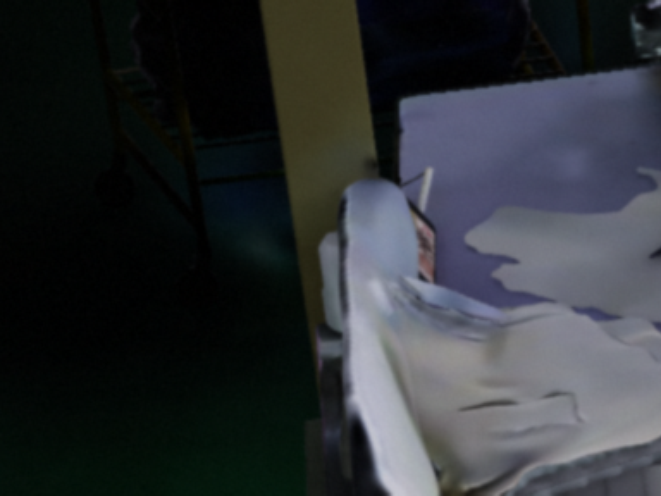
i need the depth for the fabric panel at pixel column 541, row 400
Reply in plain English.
Close to 3.8m.
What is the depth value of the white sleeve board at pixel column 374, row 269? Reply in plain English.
Looks like 3.9m.
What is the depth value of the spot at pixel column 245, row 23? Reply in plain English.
About 5.7m.
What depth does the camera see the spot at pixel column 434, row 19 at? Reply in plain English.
It's 5.6m away.
